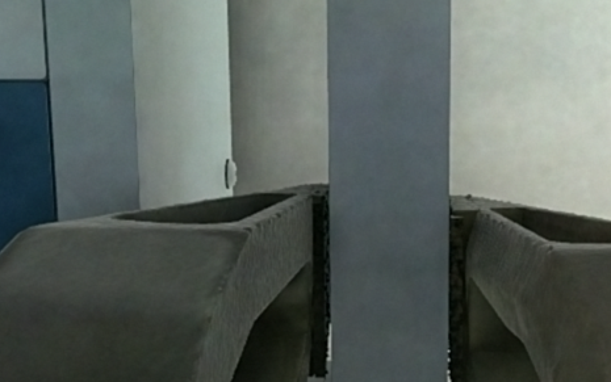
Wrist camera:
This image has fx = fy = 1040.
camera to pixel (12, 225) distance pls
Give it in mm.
Roughly 129 mm from the viewpoint.
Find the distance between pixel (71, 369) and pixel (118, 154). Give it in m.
The distance is about 0.053 m.
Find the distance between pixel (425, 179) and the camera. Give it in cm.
It's 12.4 cm away.
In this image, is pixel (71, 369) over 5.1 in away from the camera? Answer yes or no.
No
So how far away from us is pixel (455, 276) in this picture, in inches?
It's roughly 5.0 in from the lens.
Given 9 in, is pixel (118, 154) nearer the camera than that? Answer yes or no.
Yes
